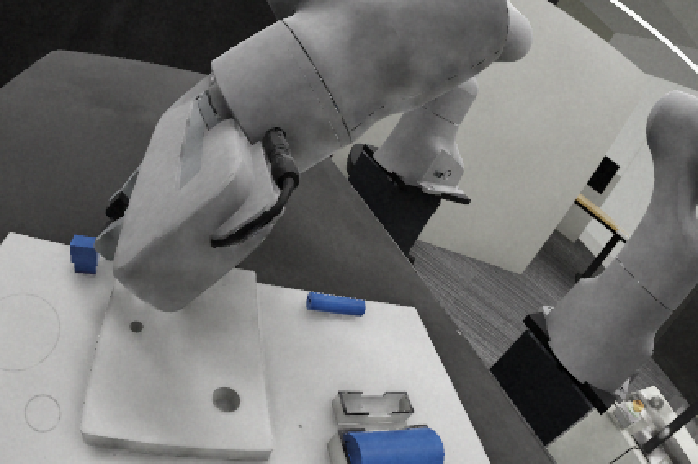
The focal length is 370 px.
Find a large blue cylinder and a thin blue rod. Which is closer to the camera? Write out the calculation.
Large blue cylinder: pixel (368, 448), depth ≈ 18.5 cm
Thin blue rod: pixel (337, 306), depth ≈ 30.4 cm
Depths: 18.5 < 30.4
Closer: large blue cylinder
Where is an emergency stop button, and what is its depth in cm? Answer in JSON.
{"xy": [631, 414], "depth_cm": 81.3}
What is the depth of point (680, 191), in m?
0.331
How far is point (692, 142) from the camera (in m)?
0.315
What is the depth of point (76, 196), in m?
0.259
